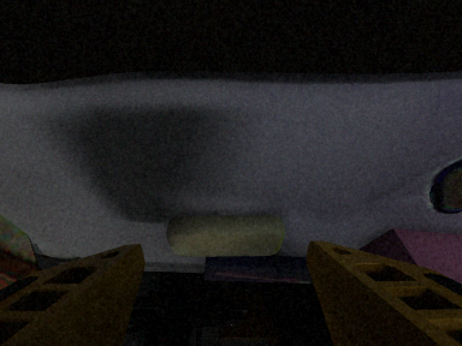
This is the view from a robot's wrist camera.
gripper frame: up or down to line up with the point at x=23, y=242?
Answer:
Down
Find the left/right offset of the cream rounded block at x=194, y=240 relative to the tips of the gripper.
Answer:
1.4 centimetres left
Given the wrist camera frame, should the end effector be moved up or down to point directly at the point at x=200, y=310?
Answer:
Down
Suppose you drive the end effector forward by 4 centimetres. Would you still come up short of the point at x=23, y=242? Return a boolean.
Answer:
False
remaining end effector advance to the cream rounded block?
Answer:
Roughly 0.7 centimetres
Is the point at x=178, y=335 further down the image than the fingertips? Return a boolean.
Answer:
True
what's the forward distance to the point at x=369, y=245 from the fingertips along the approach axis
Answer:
Roughly 2.8 centimetres
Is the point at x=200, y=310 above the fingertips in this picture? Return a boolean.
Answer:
False
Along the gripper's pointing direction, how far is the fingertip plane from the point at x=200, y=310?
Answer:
Roughly 9.3 centimetres
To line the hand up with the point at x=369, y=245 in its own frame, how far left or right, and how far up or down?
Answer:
9.3 centimetres right, 2.3 centimetres down
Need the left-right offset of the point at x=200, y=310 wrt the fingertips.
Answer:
2.8 centimetres left
